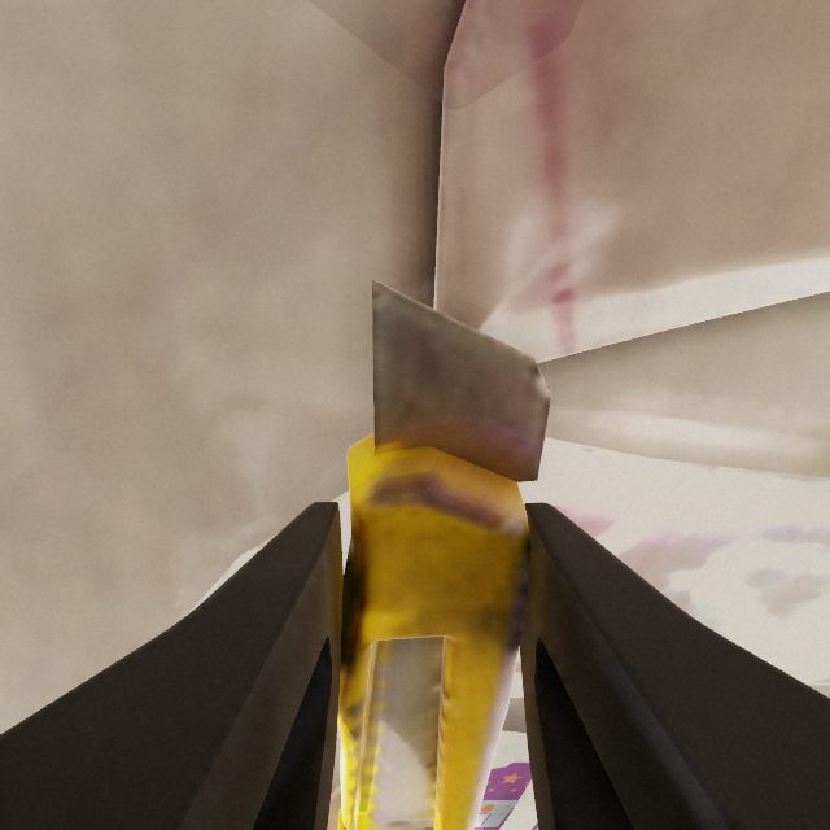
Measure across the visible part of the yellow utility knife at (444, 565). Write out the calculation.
Actual span ≈ 1.8 cm
Edge pixels: (347, 553), (528, 576)
Apparent span = √((528 − 347)² + (576 − 553)²) = 182 px
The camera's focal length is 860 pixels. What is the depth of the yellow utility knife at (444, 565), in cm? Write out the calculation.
Depth = focal length × actual span ÷ apparent span = 860 × 1.8 ÷ 182 = 8.5 cm
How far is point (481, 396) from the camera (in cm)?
7.9
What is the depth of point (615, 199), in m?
0.105
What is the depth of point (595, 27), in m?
0.091
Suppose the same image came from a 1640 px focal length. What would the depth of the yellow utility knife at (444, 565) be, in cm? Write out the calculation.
Depth = focal length × actual span ÷ apparent span = 1640 × 1.8 ÷ 182 = 16.2 cm
